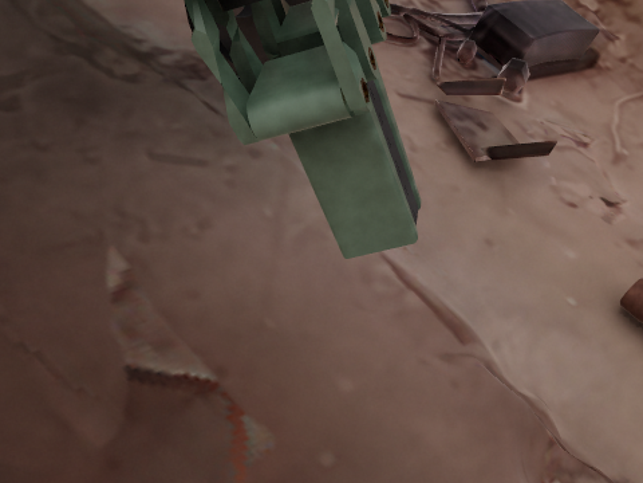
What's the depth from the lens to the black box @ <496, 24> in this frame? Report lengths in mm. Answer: Around 895 mm
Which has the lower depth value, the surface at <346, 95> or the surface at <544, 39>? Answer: The surface at <346, 95>
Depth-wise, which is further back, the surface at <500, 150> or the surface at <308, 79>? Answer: The surface at <500, 150>
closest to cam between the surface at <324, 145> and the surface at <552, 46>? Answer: The surface at <324, 145>
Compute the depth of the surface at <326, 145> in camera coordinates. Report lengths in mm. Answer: Around 268 mm
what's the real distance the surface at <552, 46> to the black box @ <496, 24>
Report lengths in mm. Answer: Around 65 mm
